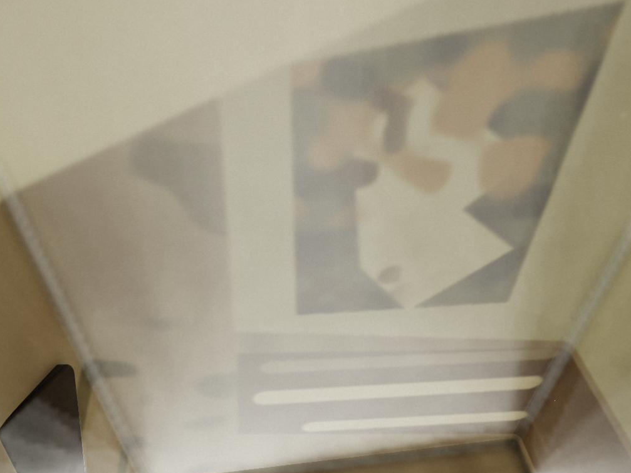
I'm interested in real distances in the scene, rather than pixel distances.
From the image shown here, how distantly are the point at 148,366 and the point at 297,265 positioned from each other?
0.088 feet

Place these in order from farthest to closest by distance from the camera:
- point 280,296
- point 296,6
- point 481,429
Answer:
point 481,429 > point 280,296 > point 296,6

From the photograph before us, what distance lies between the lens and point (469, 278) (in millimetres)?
67

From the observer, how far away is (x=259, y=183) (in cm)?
5.3

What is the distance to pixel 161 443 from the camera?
8.5 centimetres

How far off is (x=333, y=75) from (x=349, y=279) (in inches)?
1.05

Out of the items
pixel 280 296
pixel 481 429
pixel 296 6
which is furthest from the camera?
pixel 481 429

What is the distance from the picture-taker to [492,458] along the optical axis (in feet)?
0.322

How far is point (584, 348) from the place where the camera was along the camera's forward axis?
0.076 m

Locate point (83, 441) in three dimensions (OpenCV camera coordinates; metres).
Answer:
(-0.029, 0.026, 0.065)

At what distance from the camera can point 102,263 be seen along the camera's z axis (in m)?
0.057

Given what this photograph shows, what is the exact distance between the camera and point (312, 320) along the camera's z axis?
6.8 cm

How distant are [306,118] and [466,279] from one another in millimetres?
32

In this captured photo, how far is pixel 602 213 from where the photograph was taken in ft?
0.202

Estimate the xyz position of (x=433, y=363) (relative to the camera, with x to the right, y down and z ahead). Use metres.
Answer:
(0.018, 0.019, 0.079)

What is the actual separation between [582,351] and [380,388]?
1.19 inches

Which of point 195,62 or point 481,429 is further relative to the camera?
point 481,429

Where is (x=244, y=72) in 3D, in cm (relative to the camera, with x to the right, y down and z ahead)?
(-0.6, -1.4, 4.5)

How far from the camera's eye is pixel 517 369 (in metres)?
0.083

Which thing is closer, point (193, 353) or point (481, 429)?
point (193, 353)

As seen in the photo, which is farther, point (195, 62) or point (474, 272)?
point (474, 272)
